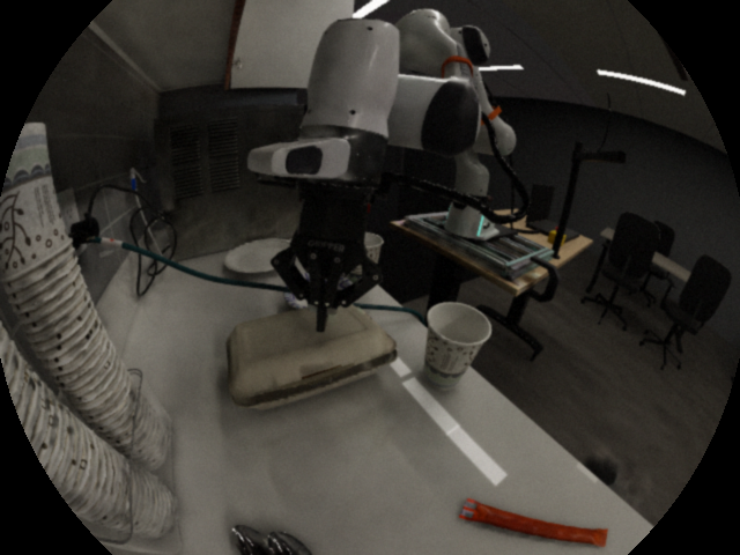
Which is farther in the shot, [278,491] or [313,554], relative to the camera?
[278,491]

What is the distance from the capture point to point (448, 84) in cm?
21.9

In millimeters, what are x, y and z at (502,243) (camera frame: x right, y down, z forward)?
(481, -124, 860)

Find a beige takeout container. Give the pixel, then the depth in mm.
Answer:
(298,352), 297 mm

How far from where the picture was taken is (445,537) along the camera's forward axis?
0.17 metres

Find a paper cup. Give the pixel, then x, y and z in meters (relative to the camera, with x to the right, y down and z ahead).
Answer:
(450, 334), at (0.123, 0.087, 0.379)

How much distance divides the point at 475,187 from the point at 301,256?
0.67 m

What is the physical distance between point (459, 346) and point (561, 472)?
0.24m

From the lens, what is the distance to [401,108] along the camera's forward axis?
23.9 cm

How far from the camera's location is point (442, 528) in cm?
17.7

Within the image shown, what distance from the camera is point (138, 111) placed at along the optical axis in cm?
46.9

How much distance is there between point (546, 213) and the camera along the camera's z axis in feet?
4.28

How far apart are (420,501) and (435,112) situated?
420 millimetres

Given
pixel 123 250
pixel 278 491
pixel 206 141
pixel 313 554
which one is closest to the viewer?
pixel 313 554

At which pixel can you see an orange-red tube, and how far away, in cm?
(476,511), 18.6 cm

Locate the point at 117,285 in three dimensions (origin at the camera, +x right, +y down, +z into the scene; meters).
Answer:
(-0.539, 0.016, 0.370)

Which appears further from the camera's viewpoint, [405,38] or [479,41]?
[479,41]

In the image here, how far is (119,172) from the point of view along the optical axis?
407 millimetres

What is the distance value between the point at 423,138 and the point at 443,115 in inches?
1.48

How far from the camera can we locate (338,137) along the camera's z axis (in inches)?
7.61
